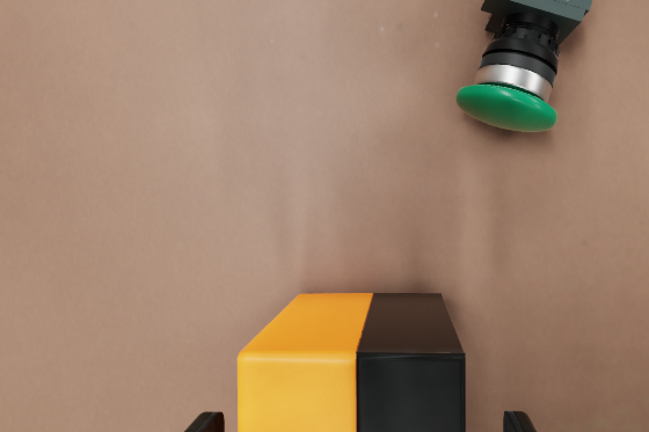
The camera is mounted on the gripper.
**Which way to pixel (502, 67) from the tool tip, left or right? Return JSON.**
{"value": "right"}

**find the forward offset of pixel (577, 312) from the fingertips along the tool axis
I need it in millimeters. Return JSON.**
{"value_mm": 50}

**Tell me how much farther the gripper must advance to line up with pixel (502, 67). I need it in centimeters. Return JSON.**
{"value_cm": 2}

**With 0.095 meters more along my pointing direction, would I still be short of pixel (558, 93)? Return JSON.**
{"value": false}

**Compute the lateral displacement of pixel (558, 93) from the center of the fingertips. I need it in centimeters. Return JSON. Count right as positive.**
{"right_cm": 8}

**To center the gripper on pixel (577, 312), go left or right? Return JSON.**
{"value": "right"}

